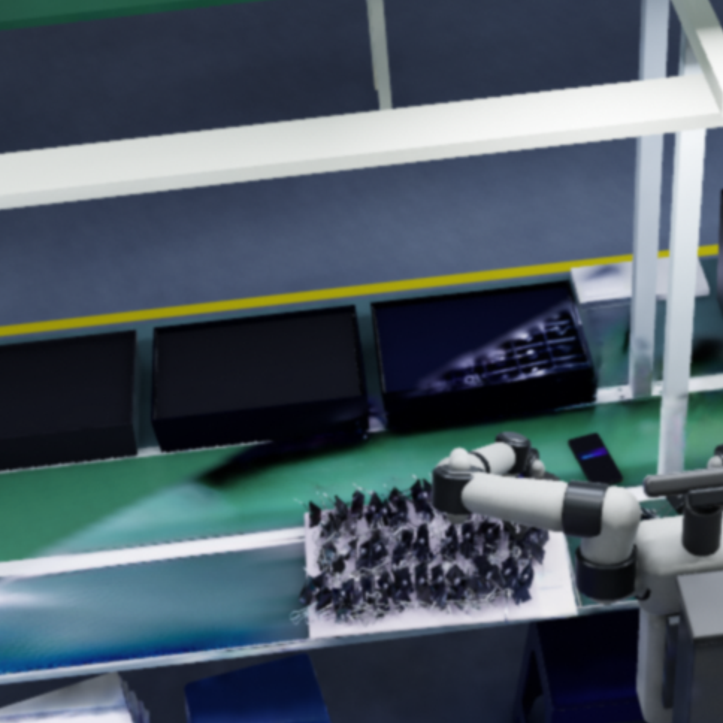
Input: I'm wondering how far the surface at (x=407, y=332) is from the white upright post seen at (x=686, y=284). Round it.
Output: It's about 3ft.
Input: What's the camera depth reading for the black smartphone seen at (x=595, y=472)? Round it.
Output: Estimated at 11ft.
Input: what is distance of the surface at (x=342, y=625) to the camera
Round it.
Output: Looks like 10ft.
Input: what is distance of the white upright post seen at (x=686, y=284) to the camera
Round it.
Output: I'd say 10ft.
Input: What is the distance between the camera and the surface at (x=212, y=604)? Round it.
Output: Maybe 11ft.
